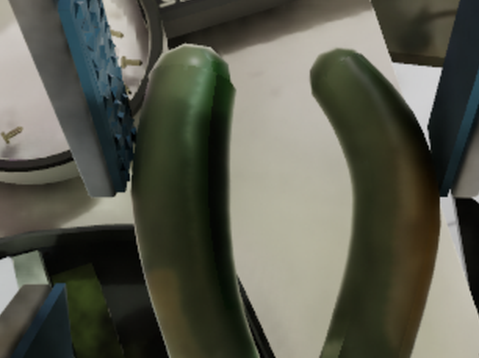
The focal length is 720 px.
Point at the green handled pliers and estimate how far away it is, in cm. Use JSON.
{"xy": [176, 279], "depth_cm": 14.6}
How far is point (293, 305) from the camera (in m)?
0.22
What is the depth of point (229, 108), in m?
0.16
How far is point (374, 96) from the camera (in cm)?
15.7
